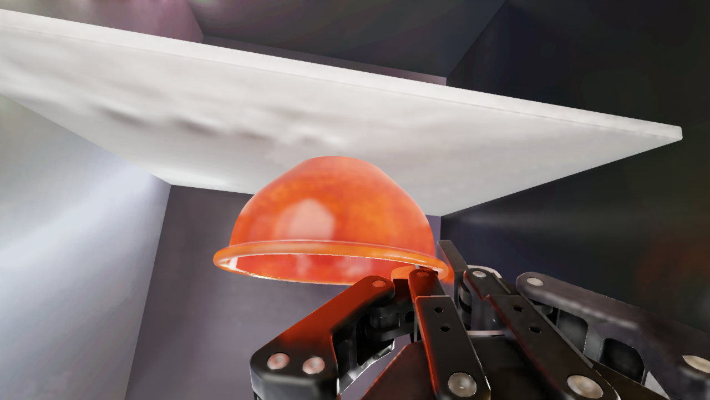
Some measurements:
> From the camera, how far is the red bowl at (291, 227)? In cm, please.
I'd estimate 11.1 cm.
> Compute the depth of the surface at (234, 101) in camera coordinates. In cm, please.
Around 12.8 cm.
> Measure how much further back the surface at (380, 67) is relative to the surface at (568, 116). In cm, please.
By about 26.1 cm.
